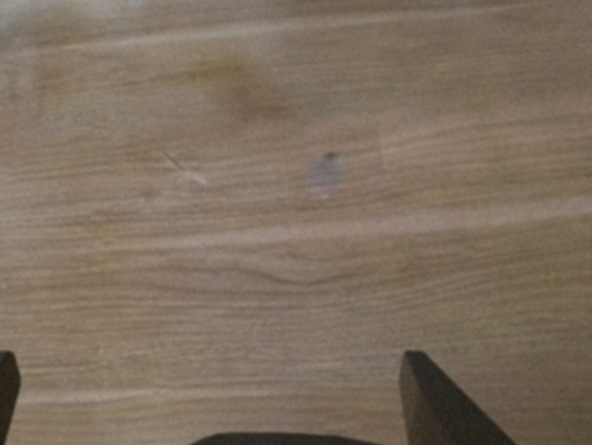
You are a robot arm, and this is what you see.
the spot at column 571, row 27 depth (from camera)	473 millimetres
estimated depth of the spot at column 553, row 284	408 millimetres
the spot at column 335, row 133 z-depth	456 millimetres
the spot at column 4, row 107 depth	484 millimetres
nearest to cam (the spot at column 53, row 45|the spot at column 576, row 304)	the spot at column 576, row 304
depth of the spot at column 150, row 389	401 millimetres
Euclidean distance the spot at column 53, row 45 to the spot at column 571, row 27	416 millimetres
